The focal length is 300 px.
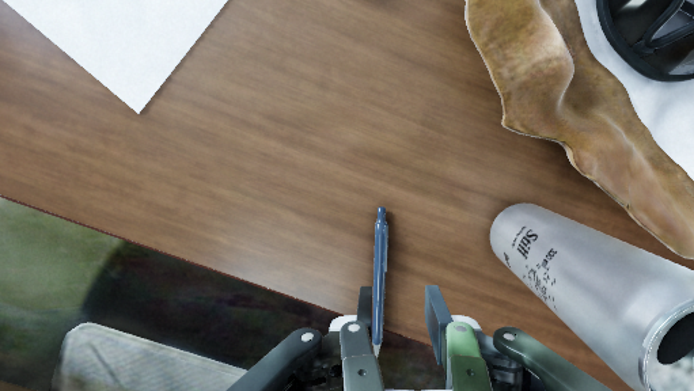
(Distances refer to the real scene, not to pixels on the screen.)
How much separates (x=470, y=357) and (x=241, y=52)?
25.7 cm

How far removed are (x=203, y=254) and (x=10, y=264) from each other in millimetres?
813

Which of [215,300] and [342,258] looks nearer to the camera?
[342,258]

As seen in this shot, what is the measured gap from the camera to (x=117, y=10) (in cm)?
25.1

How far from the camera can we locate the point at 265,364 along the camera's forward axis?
0.372 ft

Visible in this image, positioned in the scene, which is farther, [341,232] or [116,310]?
[116,310]

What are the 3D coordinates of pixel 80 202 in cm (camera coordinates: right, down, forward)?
(-22.5, 0.5, 28.7)

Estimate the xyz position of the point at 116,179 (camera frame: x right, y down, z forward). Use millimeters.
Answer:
(-193, -14, 280)

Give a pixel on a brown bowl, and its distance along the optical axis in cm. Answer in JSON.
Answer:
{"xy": [520, 16], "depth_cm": 17.1}

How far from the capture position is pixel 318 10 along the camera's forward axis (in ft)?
0.774

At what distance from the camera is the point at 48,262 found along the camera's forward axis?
0.775m

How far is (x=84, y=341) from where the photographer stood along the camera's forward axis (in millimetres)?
774

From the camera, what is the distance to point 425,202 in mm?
256

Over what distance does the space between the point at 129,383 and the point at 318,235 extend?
2.633 ft

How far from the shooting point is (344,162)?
0.257 meters

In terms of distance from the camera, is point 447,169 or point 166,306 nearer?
point 447,169

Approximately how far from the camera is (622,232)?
243 mm

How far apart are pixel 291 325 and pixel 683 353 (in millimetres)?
729

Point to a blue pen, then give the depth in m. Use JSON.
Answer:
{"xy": [379, 243], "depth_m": 0.257}
